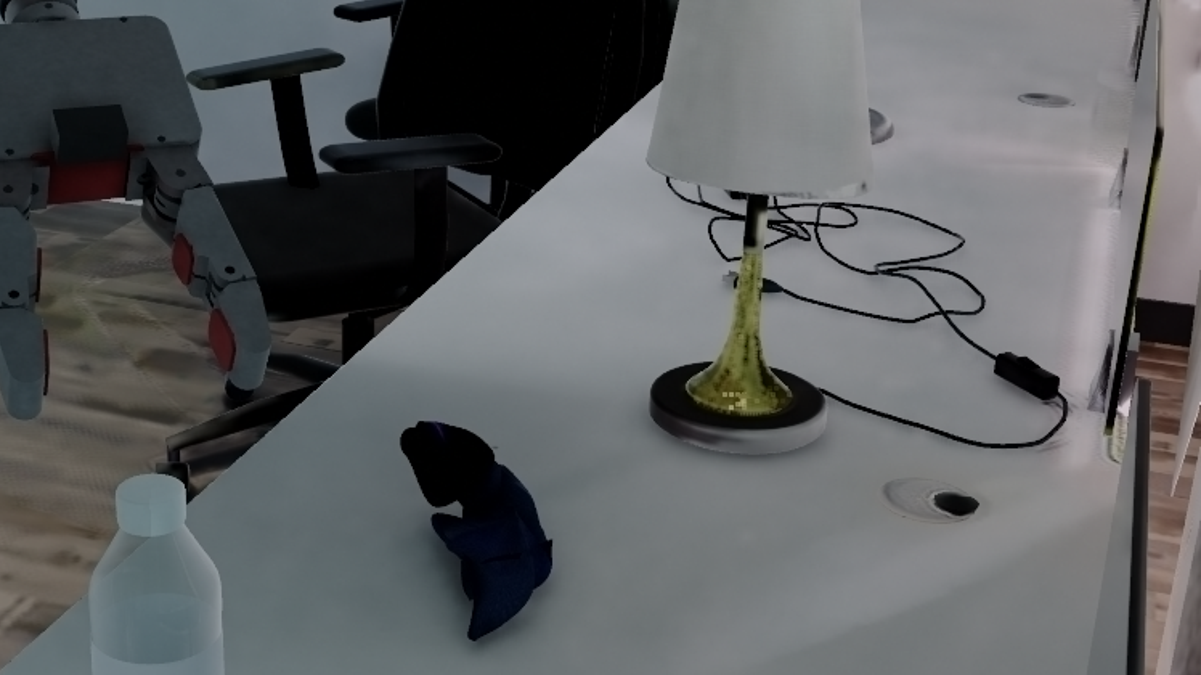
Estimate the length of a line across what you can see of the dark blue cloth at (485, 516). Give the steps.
Real size ≈ 6.7 cm
Edges: (436, 534), (532, 500)
Size in the image = √((532 - 436)² + (534 - 500)²) = 102 px
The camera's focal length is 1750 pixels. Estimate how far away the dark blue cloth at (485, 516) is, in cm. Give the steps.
Depth = focal length × real size / size in the image = 1750 × 6.7 / 102 = 115.0 cm
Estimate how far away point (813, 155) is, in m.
1.216
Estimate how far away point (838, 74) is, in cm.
121.5
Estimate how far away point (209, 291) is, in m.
1.010
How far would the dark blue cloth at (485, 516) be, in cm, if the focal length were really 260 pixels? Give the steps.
Depth = focal length × real size / size in the image = 260 × 6.7 / 102 = 17.1 cm
